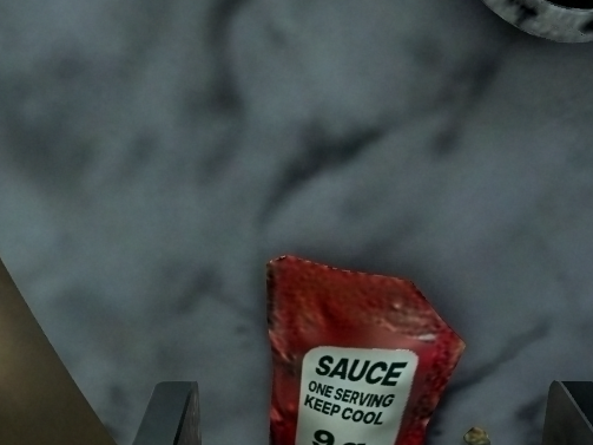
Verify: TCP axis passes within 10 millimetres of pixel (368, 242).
No
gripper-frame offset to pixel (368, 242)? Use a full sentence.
Using the gripper's own axes, the move from the fingertips to pixel (368, 242) is 2 millimetres right, 24 millimetres up and 24 millimetres forward.
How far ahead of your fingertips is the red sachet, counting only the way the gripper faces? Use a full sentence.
Only counting the approach direction, the red sachet is forward of the fingertip plane by 21 millimetres.
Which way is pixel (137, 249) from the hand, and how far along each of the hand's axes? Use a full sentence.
Expressed in the hand's own frame, the displacement to pixel (137, 249) is 44 millimetres left, 22 millimetres up and 24 millimetres forward.
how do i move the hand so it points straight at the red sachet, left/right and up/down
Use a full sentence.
In the wrist camera view, aligning the jaws with the red sachet takes a move of 2 millimetres right and 3 millimetres up.
